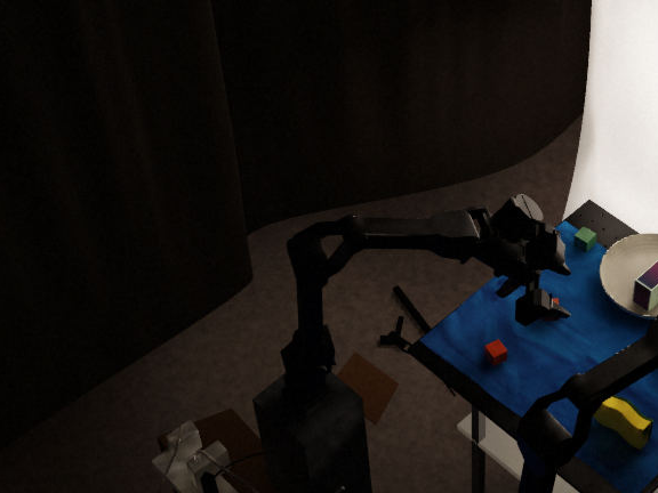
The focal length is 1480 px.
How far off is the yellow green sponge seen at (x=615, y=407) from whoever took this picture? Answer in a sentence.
It's about 2.49 m away.
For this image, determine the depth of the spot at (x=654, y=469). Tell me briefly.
Depth: 2.50 m.
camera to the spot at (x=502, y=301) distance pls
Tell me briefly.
2.74 m or so.
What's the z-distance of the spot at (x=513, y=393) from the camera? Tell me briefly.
2.61 m from the camera.
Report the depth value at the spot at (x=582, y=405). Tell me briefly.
Maybe 2.06 m.
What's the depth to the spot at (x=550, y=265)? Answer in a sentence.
It's 2.42 m away.
